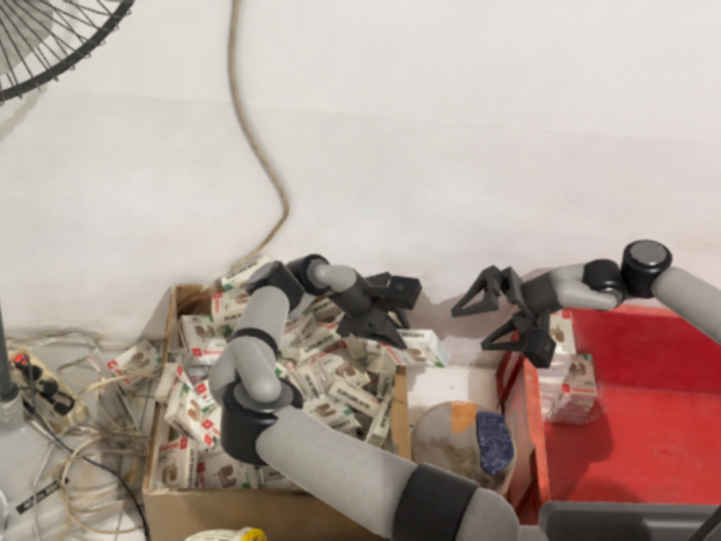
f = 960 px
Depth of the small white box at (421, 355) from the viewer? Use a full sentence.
As far as I can tell, the small white box at (421, 355) is 142 centimetres from the camera.
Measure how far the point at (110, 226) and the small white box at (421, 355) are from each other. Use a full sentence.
The actual distance between the point at (110, 226) and the small white box at (421, 355) is close to 56 centimetres.
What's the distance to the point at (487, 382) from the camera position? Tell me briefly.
The point at (487, 382) is at a depth of 186 centimetres.
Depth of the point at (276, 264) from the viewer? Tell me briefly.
The point at (276, 264) is at a depth of 128 centimetres.
